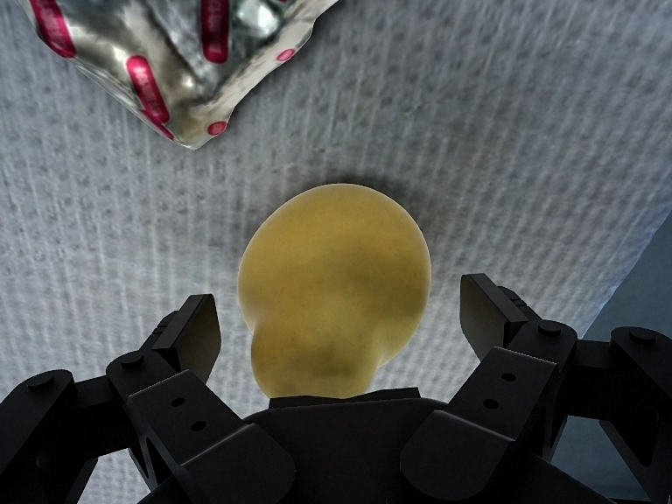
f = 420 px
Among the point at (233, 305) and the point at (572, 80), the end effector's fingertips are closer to the point at (233, 305).
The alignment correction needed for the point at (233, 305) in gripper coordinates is 5 centimetres left and 3 centimetres down.
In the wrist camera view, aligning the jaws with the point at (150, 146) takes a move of 7 centimetres left and 5 centimetres up.
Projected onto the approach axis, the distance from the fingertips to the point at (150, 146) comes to 3 centimetres.
